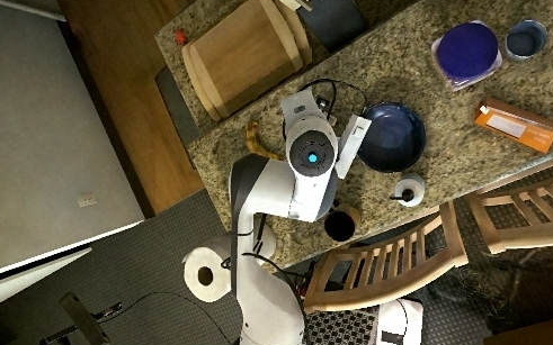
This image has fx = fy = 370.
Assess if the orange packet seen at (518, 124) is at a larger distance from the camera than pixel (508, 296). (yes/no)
no
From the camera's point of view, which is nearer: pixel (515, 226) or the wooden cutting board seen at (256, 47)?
the wooden cutting board seen at (256, 47)
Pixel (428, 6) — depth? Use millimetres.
approximately 913 mm
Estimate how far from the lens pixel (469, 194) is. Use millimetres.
approximately 1175 mm
